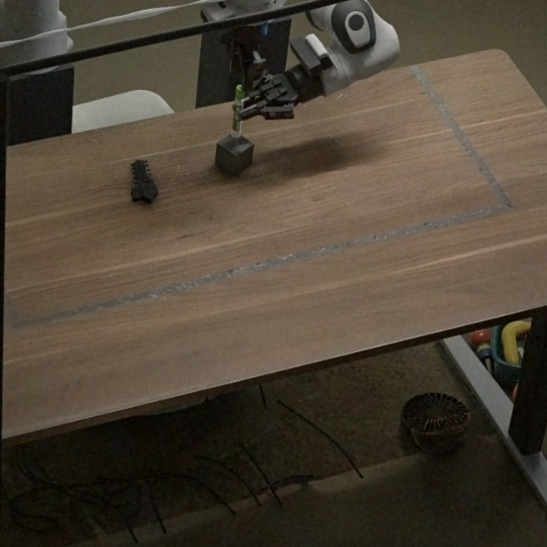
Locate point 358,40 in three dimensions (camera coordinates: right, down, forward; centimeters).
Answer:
(16.5, -45.0, 441.5)

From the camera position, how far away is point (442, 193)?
453.5 cm

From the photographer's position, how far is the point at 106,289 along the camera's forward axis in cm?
425.3

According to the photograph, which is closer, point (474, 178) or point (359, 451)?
point (474, 178)

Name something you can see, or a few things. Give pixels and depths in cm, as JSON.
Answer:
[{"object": "toy banana", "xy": [509, 331], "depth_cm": 536.0}, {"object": "dark grey block", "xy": [226, 151], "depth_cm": 448.7}]

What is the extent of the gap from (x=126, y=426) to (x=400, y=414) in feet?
2.08

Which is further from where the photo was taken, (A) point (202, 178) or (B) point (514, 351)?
(B) point (514, 351)

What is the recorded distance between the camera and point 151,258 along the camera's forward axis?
4.33 metres

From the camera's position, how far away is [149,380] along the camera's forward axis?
409.8cm

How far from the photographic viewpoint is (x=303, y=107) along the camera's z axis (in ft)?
15.36

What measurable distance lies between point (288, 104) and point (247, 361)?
57.1 cm

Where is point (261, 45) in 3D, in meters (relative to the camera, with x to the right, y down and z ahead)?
(-0.026, -0.490, 4.909)

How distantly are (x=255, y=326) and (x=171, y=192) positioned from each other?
15.34 inches

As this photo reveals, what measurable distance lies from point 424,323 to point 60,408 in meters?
0.71

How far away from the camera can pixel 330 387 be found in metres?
5.30

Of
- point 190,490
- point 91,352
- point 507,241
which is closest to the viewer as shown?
point 91,352

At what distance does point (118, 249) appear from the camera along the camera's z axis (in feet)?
14.21

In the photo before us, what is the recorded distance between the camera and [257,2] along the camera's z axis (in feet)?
13.79
